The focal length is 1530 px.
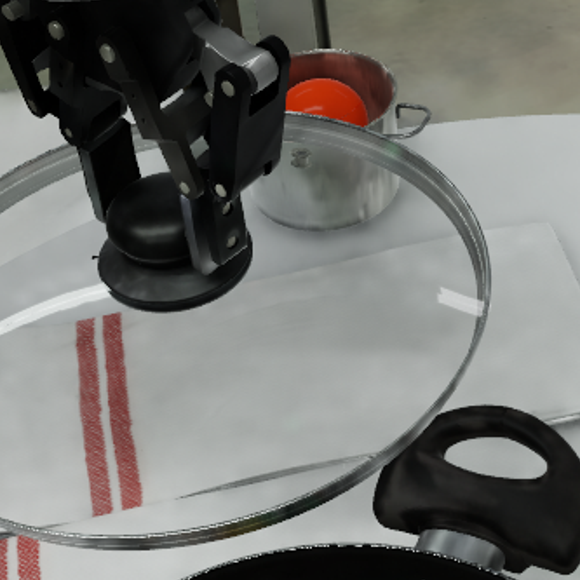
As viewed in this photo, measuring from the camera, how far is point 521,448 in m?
0.727

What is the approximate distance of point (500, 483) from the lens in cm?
57.5

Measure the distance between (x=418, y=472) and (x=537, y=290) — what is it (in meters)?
0.245

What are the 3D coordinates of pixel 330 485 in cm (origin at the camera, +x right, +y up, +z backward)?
(1.4, -6.5, -51.8)

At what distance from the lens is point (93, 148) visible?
57.4 cm

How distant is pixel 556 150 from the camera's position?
910 millimetres

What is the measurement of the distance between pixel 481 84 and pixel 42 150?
822mm

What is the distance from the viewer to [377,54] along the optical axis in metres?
2.298

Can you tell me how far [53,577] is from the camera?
70.5 cm

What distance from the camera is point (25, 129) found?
1656 millimetres

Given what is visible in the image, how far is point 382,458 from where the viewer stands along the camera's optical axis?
526 mm

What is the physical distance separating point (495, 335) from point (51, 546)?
0.244m

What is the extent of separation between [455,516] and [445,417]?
0.139 ft

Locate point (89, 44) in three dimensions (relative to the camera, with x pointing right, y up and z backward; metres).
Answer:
(-0.069, 0.085, -0.528)

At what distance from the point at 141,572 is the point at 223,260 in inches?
7.94

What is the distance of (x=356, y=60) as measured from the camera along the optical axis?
89.3cm

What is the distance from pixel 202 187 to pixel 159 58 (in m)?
0.052

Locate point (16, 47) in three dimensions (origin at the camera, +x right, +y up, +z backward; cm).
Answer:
(-10.0, 8.9, -56.1)
